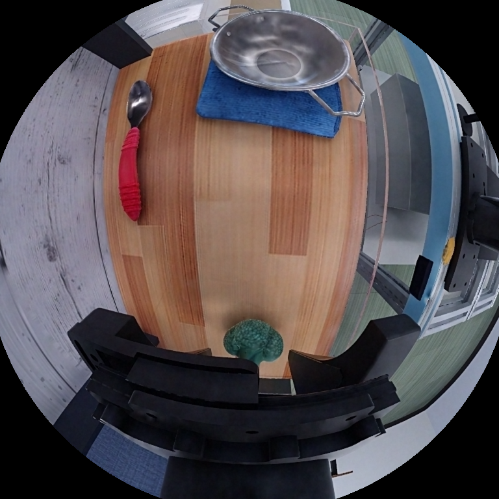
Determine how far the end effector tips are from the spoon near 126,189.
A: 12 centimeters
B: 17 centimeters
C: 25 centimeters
B
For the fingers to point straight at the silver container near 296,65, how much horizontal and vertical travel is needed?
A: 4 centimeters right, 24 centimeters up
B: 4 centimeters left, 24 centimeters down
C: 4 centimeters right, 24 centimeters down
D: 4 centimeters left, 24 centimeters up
A
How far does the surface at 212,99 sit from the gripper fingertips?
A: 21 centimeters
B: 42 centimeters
A
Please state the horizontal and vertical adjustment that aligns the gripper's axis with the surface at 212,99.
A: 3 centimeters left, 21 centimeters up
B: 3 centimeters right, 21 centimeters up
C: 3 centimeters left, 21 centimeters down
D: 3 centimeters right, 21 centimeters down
A
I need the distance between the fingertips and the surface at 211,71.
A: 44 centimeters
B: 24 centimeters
B
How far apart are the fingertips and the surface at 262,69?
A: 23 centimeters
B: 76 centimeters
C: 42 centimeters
A
